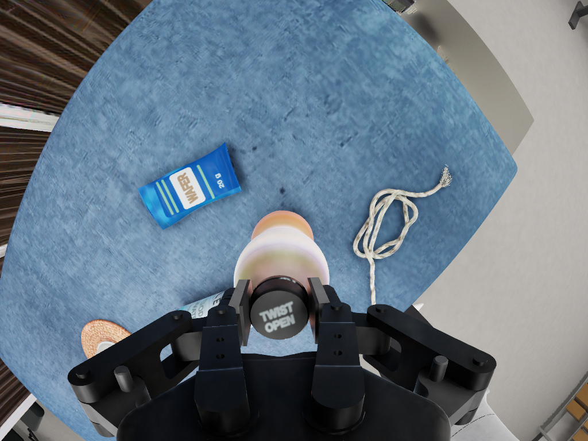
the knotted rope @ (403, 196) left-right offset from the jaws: Right 16.2 centimeters.
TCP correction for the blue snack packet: Left 10.3 centimeters, then up 5.5 centimeters.
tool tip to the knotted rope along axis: 18.9 centimeters.
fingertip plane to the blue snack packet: 17.1 centimeters.
